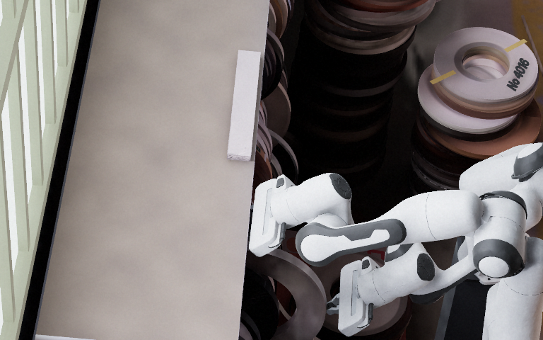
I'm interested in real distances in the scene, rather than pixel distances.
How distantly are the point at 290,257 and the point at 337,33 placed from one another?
167.7cm

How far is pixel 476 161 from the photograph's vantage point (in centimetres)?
584.4

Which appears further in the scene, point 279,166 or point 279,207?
point 279,166

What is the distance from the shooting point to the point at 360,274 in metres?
4.144

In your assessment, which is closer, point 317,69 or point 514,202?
point 514,202

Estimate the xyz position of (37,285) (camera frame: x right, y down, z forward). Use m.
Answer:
(-0.586, 0.288, 4.237)

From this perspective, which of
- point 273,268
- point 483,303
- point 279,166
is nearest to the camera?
point 273,268

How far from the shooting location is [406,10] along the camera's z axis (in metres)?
5.487

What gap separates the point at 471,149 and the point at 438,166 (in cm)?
21.7

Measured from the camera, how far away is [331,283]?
5.405 m

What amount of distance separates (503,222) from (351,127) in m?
2.305

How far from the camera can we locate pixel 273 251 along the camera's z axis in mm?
4060

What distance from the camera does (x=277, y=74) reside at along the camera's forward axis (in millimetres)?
4833

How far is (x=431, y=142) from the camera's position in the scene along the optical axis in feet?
19.268

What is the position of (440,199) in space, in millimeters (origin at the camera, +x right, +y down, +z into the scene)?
(376, 65, 3758)

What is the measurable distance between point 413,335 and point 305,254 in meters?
2.046

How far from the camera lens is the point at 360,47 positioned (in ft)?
18.504
